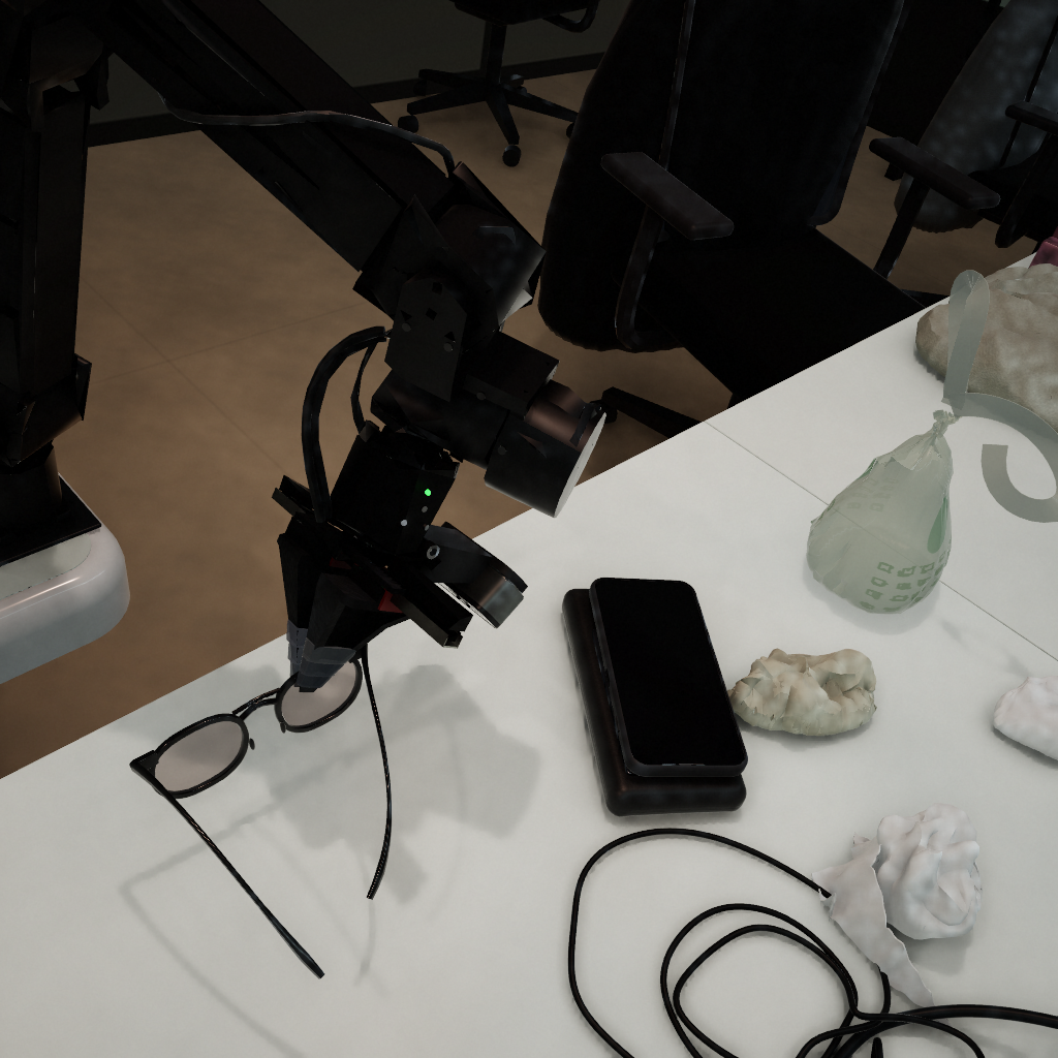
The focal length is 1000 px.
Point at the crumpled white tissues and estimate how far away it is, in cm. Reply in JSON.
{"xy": [926, 859], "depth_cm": 56.7}
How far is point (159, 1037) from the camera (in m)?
0.49
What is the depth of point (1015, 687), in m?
0.77
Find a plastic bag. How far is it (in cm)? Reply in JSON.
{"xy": [903, 504], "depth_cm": 74.8}
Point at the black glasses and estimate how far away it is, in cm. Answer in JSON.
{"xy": [193, 773], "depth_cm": 53.5}
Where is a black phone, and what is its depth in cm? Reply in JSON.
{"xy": [665, 661], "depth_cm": 67.9}
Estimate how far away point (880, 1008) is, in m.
0.56
